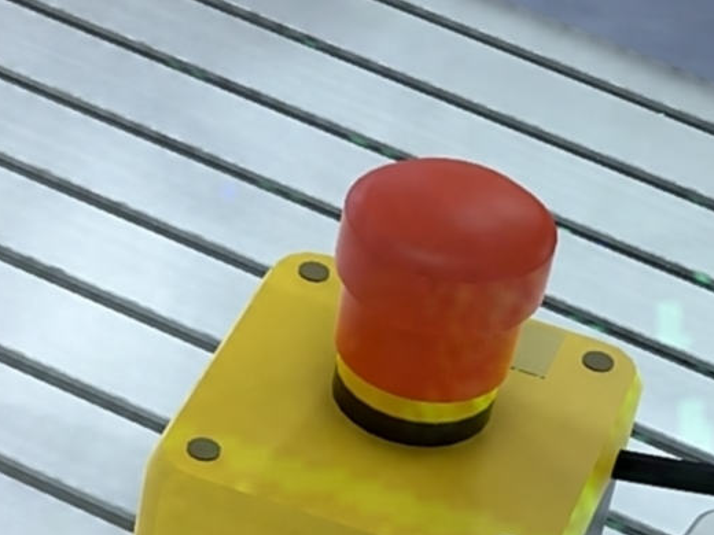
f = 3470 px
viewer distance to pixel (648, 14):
237 cm
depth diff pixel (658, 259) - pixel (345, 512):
19 cm
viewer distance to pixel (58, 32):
82 cm
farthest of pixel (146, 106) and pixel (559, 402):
pixel (146, 106)
